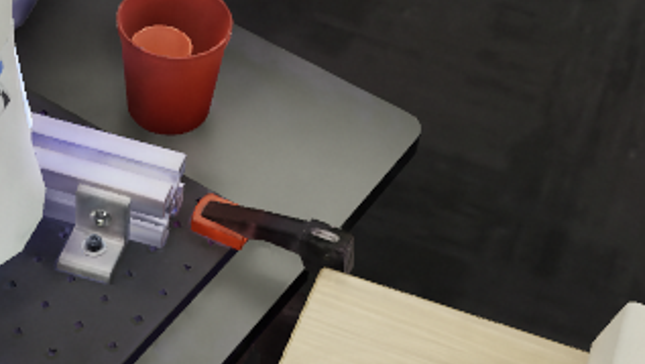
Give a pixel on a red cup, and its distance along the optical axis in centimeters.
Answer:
(167, 90), 114.7 centimeters

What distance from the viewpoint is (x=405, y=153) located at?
1204mm

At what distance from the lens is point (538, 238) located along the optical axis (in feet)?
6.962

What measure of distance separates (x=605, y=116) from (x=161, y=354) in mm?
1319

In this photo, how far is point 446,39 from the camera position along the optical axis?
234.9 cm

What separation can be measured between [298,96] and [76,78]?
0.154 meters

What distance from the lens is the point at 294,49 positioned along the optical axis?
90.68 inches

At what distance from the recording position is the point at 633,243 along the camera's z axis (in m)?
2.134

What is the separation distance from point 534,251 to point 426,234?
131 millimetres

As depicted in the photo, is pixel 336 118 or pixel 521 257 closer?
pixel 336 118

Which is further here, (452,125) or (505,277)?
(452,125)

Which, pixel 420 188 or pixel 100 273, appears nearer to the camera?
pixel 100 273

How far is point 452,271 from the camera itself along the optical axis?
207.2 cm

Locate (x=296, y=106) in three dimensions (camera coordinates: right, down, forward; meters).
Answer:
(-0.018, -0.052, 1.219)

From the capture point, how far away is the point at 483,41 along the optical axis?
2.354 m

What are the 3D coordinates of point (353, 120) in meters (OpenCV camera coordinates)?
(0.021, -0.042, 1.216)

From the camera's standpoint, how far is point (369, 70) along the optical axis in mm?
2292

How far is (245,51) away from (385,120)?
115mm
